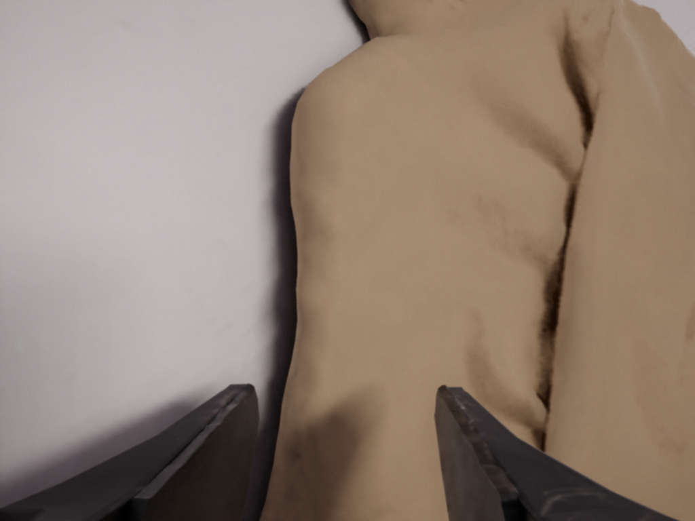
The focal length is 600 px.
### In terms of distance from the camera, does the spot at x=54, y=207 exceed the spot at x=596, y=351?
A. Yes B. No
B.

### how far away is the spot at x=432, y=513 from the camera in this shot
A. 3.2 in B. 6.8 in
B.

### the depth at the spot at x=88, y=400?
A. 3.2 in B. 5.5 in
B.

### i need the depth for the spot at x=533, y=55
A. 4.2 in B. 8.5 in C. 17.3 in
B.

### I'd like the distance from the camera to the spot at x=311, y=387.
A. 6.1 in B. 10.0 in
A.

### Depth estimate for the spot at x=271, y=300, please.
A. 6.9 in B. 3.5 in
A.

